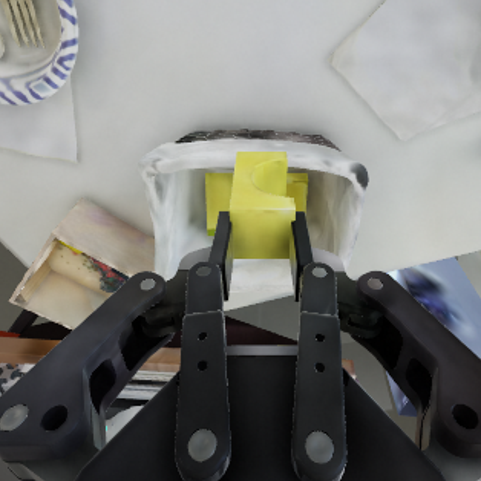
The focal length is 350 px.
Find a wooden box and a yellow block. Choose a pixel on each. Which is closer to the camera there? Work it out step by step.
Wooden box: pixel (55, 267), depth ~ 44.6 cm
Yellow block: pixel (256, 189), depth ~ 16.8 cm
Comparison: 16.8 < 44.6
Answer: yellow block
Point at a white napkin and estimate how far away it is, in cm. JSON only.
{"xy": [451, 28], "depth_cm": 28.6}
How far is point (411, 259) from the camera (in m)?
0.434
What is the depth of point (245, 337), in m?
0.634
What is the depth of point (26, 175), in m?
0.379
